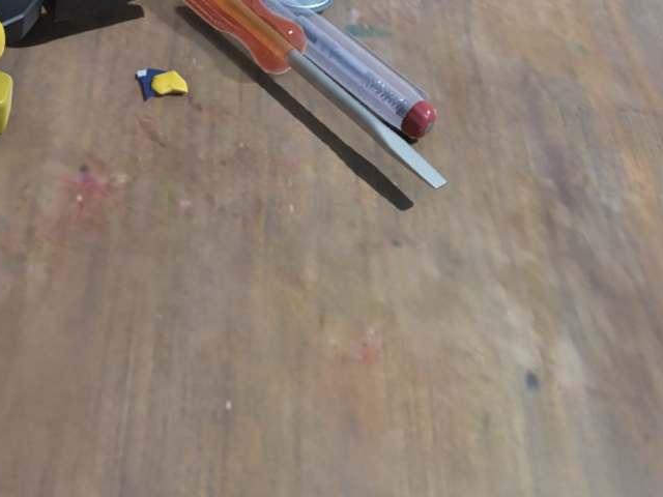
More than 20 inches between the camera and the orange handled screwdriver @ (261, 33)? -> No
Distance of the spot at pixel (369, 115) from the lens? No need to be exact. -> 14 inches
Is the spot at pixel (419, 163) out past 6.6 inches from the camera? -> Yes
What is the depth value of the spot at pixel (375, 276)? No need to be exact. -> 13 inches
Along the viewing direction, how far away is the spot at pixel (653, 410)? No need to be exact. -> 13 inches
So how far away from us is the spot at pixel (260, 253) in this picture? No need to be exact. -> 13 inches
